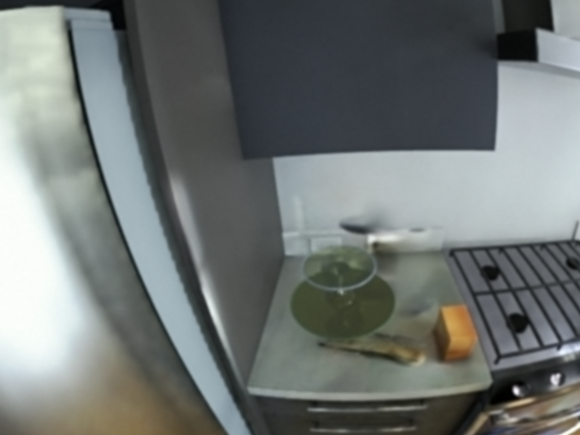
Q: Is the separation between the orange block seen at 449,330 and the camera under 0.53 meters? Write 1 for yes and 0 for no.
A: 0
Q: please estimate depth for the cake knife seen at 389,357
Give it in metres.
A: 0.734 meters.
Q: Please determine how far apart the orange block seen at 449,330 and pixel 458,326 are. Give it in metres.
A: 0.032 meters.
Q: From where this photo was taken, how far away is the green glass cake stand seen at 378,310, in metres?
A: 0.755 meters.
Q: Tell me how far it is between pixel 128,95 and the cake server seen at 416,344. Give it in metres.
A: 0.893 meters.
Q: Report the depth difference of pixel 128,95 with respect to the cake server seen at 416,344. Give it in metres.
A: -0.376 meters.
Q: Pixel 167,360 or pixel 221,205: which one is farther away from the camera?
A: Pixel 221,205.
